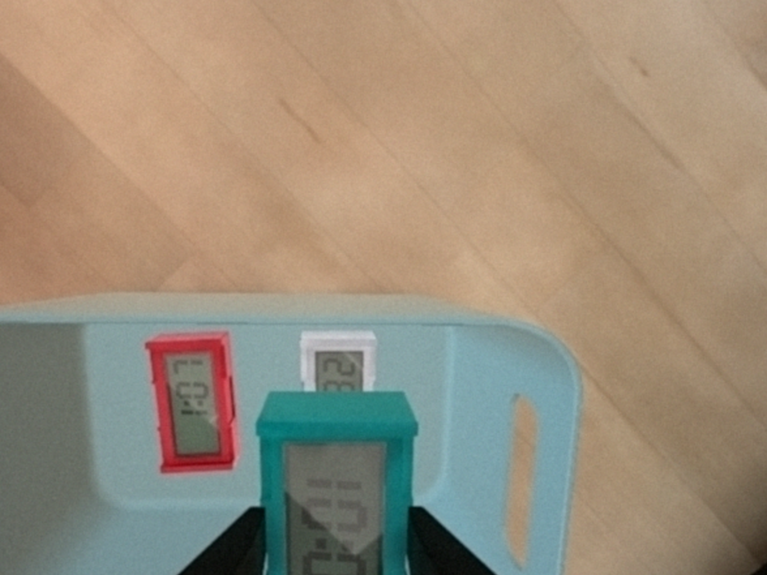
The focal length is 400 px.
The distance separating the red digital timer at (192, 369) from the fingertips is 4 in.
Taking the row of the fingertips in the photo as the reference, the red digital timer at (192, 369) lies above it.
